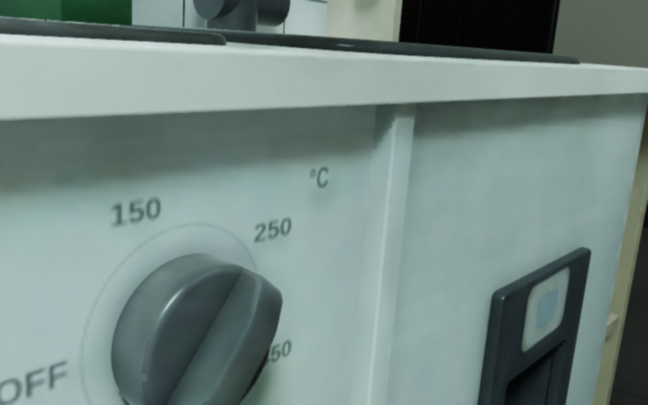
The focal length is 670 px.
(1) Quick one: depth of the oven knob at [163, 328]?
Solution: Approximately 14.0 centimetres.
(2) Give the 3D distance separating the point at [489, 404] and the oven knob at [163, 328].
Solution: Approximately 20.5 centimetres.
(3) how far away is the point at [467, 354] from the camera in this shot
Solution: Approximately 28.7 centimetres.
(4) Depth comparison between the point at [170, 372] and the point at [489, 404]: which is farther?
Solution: The point at [489, 404].
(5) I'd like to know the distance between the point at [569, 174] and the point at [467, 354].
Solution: Approximately 11.1 centimetres.
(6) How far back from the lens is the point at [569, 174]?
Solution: Approximately 33.6 centimetres.
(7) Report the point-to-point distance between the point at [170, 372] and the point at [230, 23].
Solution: Approximately 32.9 centimetres.
